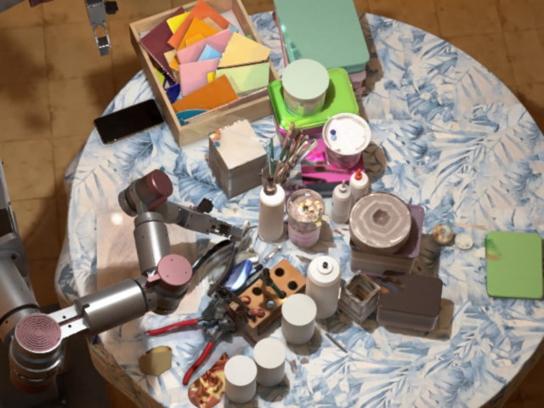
Compute the depth of the maroon tile seen at 158,39 in camera coordinates.
4.04 m
what is distance of the black handled pliers seen at 217,247 to the camera
3.78 m
What is the Euclidean distance between the green lidded tub seen at 308,97 and the maroon tile seen at 158,39?
0.49 m
Say how far the black handled pliers seen at 217,247 is from the white glue bottle seen at 274,203.
0.18 m
what depth is the pale yellow-orange tile seen at 237,54 at
3.97 m
